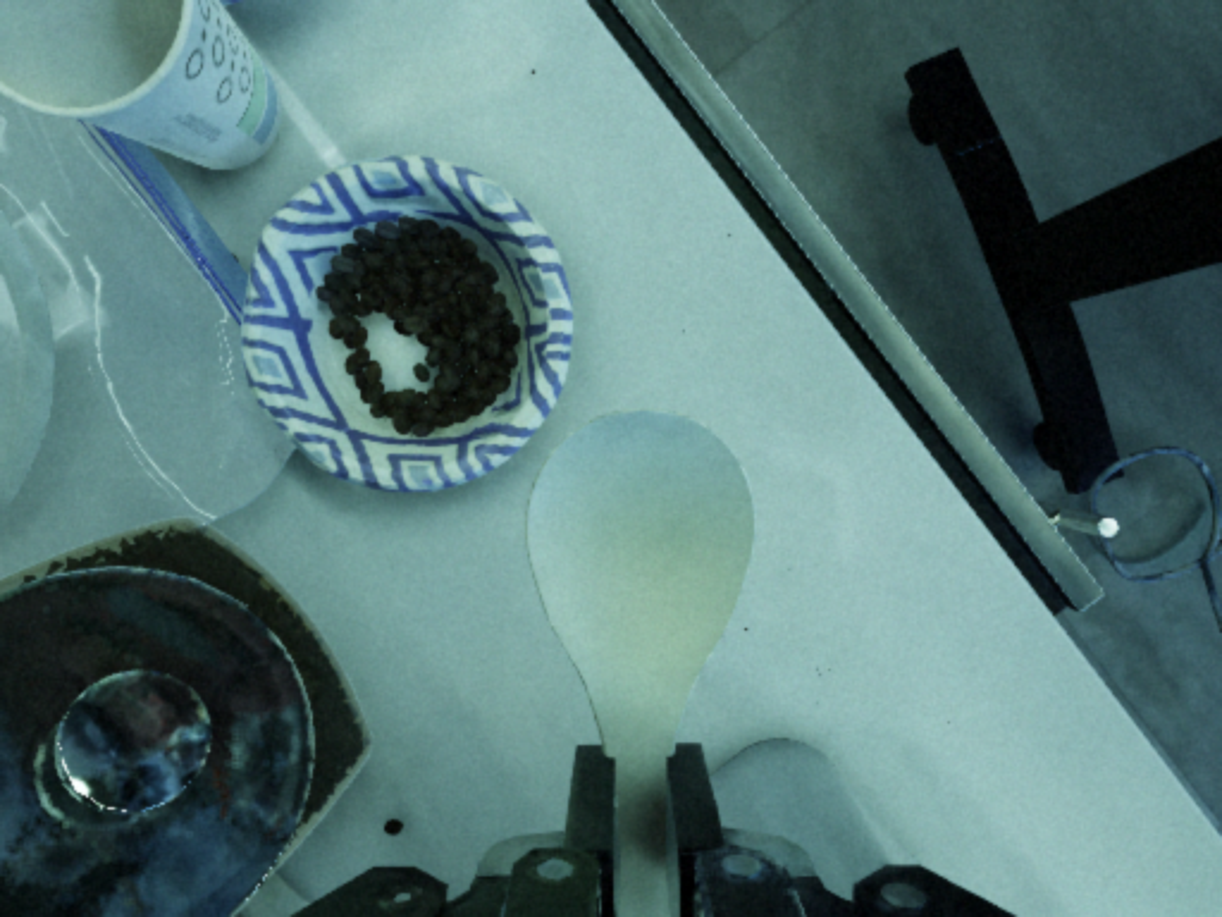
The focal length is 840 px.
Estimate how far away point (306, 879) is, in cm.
43.4
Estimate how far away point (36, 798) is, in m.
0.252
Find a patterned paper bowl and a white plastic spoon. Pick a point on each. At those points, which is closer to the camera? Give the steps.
Patterned paper bowl: at (309, 407), depth: about 39.5 cm
White plastic spoon: at (633, 540), depth: about 14.2 cm
Compare the depths: 14.2 < 39.5
Closer to the camera: white plastic spoon
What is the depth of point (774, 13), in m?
1.237
